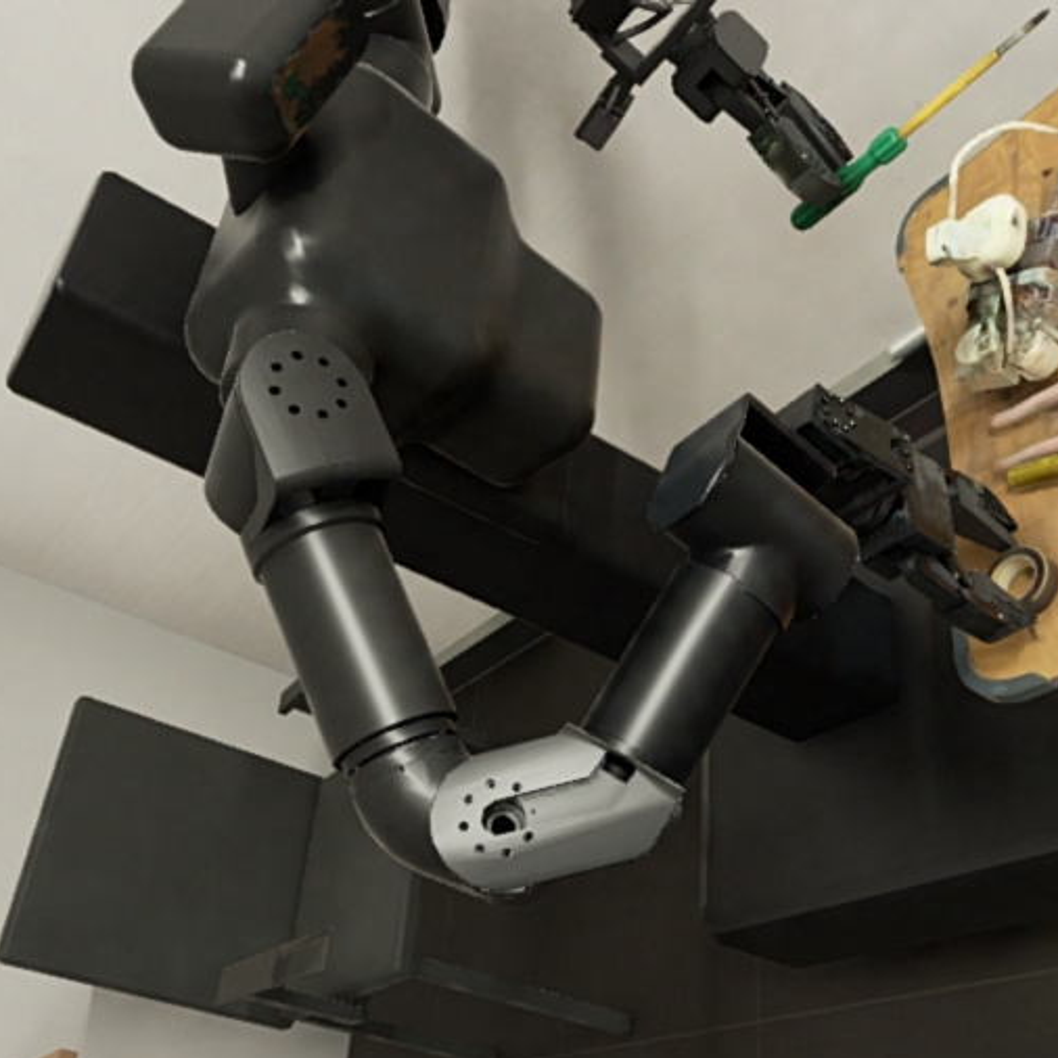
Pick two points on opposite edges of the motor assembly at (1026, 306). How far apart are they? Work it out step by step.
Actual size ≈ 15.4 cm
Edges: (1002, 194), (1043, 378)
Apparent size = √((1043 - 1002)² + (378 - 194)²) = 189 px
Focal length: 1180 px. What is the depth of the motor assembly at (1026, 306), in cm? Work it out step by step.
Distance from the camera = focal length × actual size / apparent size = 1180 × 15.4 / 189 = 96.1 cm
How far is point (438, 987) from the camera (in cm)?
243.5
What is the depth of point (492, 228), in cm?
93.9
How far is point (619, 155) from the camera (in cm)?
158.3
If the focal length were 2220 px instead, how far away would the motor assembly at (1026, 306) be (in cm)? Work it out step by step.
Distance from the camera = focal length × actual size / apparent size = 2220 × 15.4 / 189 = 180.9 cm
